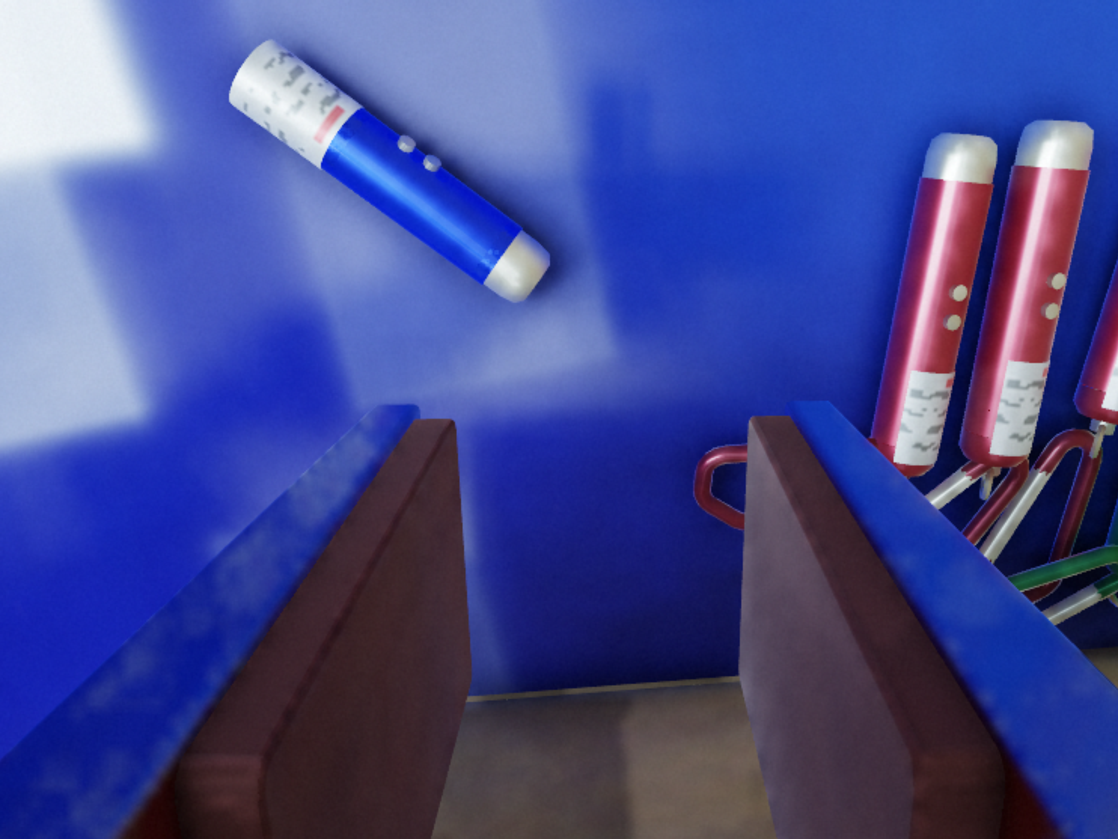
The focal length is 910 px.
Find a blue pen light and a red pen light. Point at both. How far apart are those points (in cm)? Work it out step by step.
Blue pen light: pixel (386, 169), depth: about 16.1 cm
Red pen light: pixel (1023, 348), depth: about 17.1 cm
Difference in the image plane: about 12.1 cm
Depth difference = 17.1 - 16.1 = 1.0 cm
Straight-line distance = sqrt(difference in the image plane^2 + depth difference^2) = sqrt(12.1^2 + 1.0^2) = 12.1 cm
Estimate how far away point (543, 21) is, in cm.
16.6
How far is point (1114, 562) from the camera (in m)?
0.19
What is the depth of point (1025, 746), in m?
0.03
